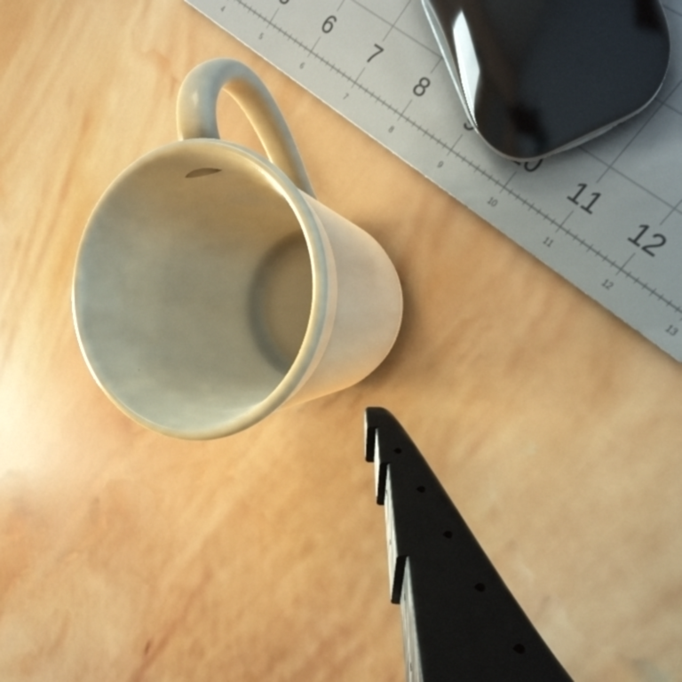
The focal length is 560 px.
Estimate the camera's range to the mug located at <262, 325>. In centimetres, please. Tell me briefly.
I'd say 24.0 centimeters.
what is distance between pixel <420, 127> and the mug located at <262, 325>
In centimetres, please. Tell me briefly.
I get 10.3 centimeters.
Is pixel <216, 336> at less than 10 centimeters from the camera? (Y/N)
N
Which one is less deep in the scene, pixel <311, 323> or pixel <349, 81>? Tell me briefly.
Pixel <311, 323> is in front.
Tell me the distance from the camera to pixel <392, 72>. In centimetres, please. Tell me briefly.
Estimated at 22.3 centimeters.
Quick one: pixel <463, 572> nearer the lens than pixel <646, 164>? (Y/N)
Y
Tell me the distance from the camera to pixel <420, 127>. In centimetres, please. Tell me briefly.
21.9 centimeters or so.
For the log: distance between pixel <216, 336> and pixel <646, 164> (centimetres)? Tell me briefly.
It comes to 16.4 centimeters.
